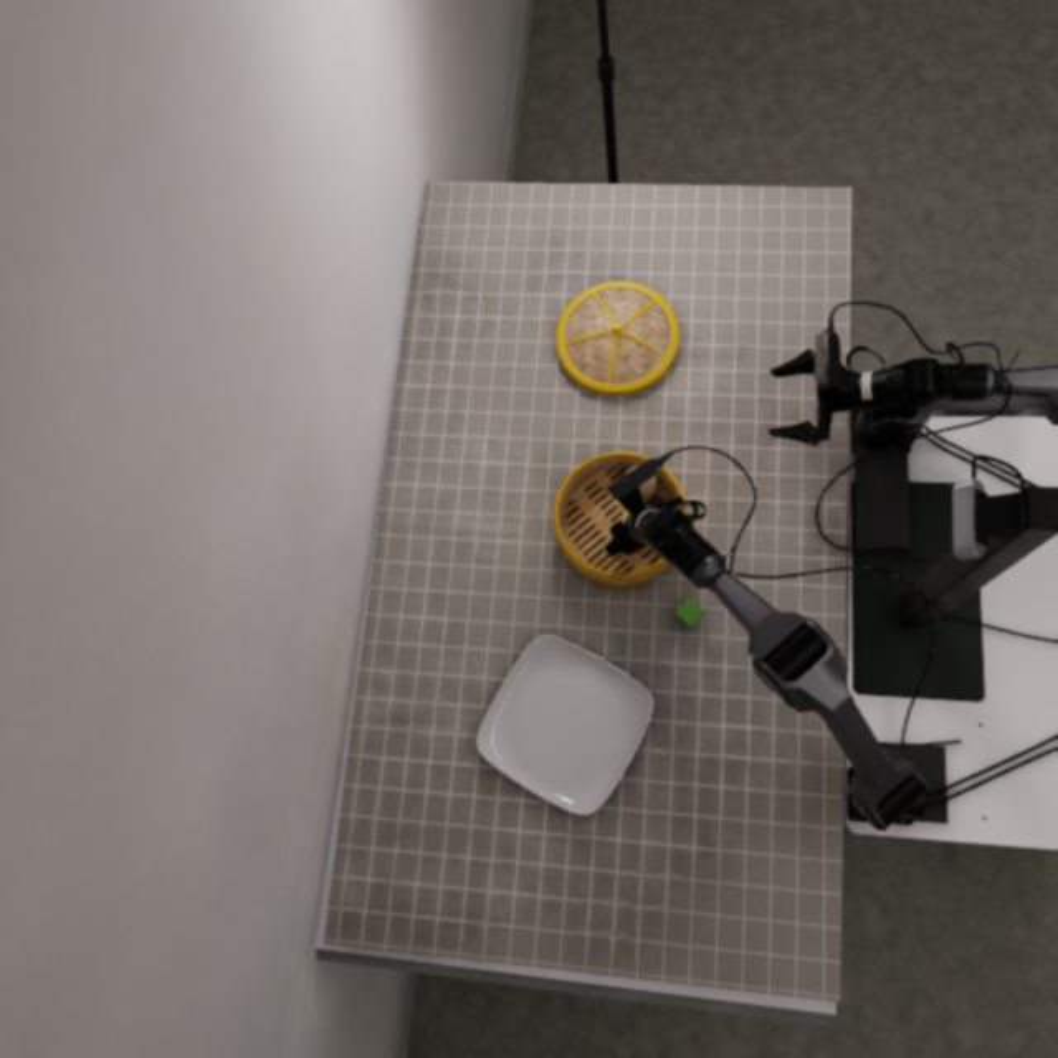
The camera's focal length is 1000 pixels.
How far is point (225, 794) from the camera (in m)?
1.219
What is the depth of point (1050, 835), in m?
1.496
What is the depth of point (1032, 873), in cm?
215.5
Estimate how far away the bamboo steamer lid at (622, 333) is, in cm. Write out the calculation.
Real span ≈ 22.0 cm
Edge pixels: (575, 380), (660, 296)
Span in pixels = sqrt((660 - 575)^2 + (380 - 296)^2) = 120 px
Distance from the camera = focal length * real span / span in pixels = 1000 * 22.0 / 120 = 183.3 cm
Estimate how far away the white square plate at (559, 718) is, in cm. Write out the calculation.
Real span ≈ 23.9 cm
Edge pixels: (527, 788), (604, 659)
Span in pixels = sqrt((604 - 527)^2 + (788 - 659)^2) = 150 px
Distance from the camera = focal length * real span / span in pixels = 1000 * 23.9 / 150 = 159.3 cm
